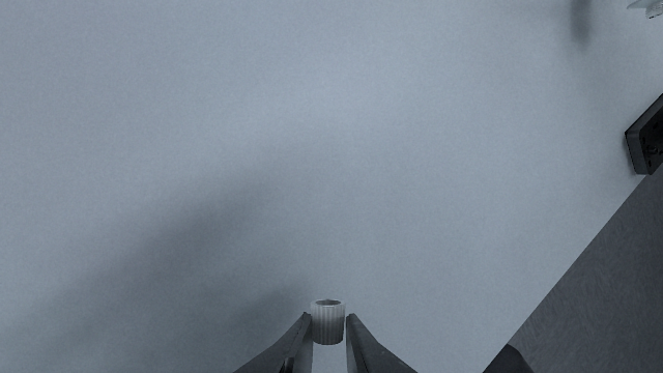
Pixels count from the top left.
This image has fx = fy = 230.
Which sits in front relative to the camera, the spot at pixel (644, 141) or the ribbed tube cap located at (329, 317)?
ribbed tube cap located at (329, 317)
How far back from the lens is the spot at pixel (528, 319)? Report lengths in cm. Leave out the unit.
143.7
What depth would a depth sensor at the camera report for the spot at pixel (352, 333)? Report lengths in cm. Leave out the unit.
8.1
What's the z-distance of the spot at pixel (642, 124) from the camera? Report lengths in cm. Leave out the unit.
29.9
